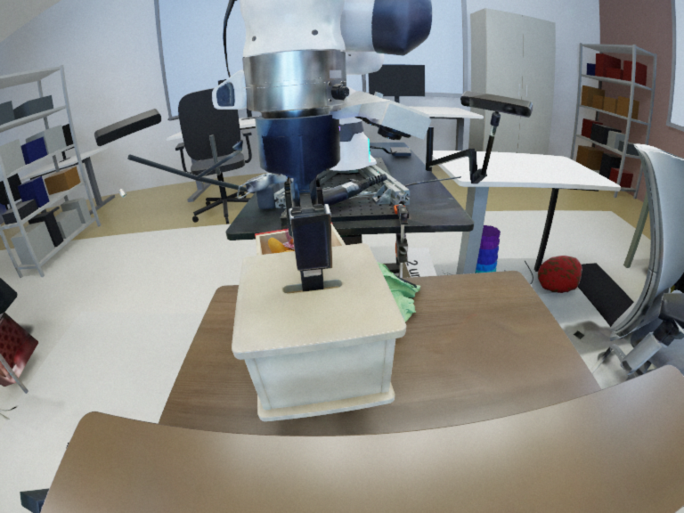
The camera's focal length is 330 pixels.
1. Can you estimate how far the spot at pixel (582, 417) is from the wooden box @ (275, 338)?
27.7 cm.
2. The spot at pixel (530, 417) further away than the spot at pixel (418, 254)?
Nope.
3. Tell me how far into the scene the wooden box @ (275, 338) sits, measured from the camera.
26.4 cm.
